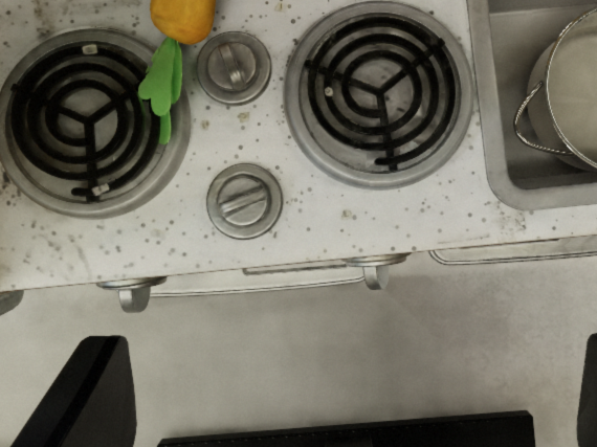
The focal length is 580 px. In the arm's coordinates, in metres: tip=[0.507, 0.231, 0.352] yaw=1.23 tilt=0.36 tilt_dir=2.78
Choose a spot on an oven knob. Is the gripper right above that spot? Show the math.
Oven knob: at (132, 304)
Spot straight below the gripper: (335, 239)
Gap right in the image: about -0.153 m
Gap up in the image: about -0.050 m
Image right, in the arm's axes = (cos(yaw), sin(yaw)) = (cos(1.23), sin(1.23)) = (0.334, 0.942)
Image up, in the arm's axes = (-sin(yaw), cos(yaw)) = (-0.942, 0.334)
Move = gap right * image right + gap up * image up = -0.153 * (0.334, 0.942) + (-0.050) * (-0.942, 0.334) = (-0.004, -0.161) m
Goal = tip + move = (0.507, 0.231) + (-0.004, -0.161) = (0.503, 0.070) m
Distance to move = sqrt((-0.004)^2 + (-0.161)^2) = 0.161 m
Lined up (within 0.02 m)? 0.161 >= 0.02, so no
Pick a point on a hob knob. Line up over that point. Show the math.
Hob knob: at (234, 67)
Spot straight below the gripper: (335, 239)
Gap right in the image: about -0.069 m
Gap up in the image: about 0.118 m
Image right, in the arm's axes = (cos(yaw), sin(yaw)) = (cos(1.23), sin(1.23)) = (0.334, 0.942)
Image up, in the arm's axes = (-sin(yaw), cos(yaw)) = (-0.942, 0.334)
Move = gap right * image right + gap up * image up = -0.069 * (0.334, 0.942) + 0.118 * (-0.942, 0.334) = (-0.134, -0.026) m
Goal = tip + move = (0.507, 0.231) + (-0.134, -0.026) = (0.373, 0.205) m
Distance to move = sqrt((-0.134)^2 + (-0.026)^2) = 0.136 m
Lined up before the move (within 0.02 m)? 0.136 >= 0.02, so no
